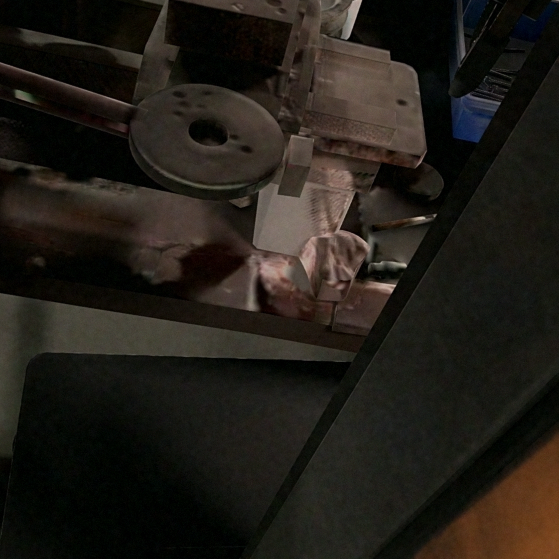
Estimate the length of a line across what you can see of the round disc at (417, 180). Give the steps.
True size ≈ 5.5 cm
Opposite edges: (395, 169), (440, 191)
Size in the image = sqrt((440 - 395)^2 + (191 - 169)^2) = 50 px
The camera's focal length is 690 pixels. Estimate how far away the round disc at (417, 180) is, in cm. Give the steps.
Distance from the camera = focal length * true size / size in the image = 690 * 5.5 / 50 = 75.9 cm
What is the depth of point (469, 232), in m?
0.22
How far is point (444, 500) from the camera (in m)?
0.23
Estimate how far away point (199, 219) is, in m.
0.69
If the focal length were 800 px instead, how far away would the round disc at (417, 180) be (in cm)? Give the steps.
Distance from the camera = focal length * true size / size in the image = 800 * 5.5 / 50 = 88.0 cm
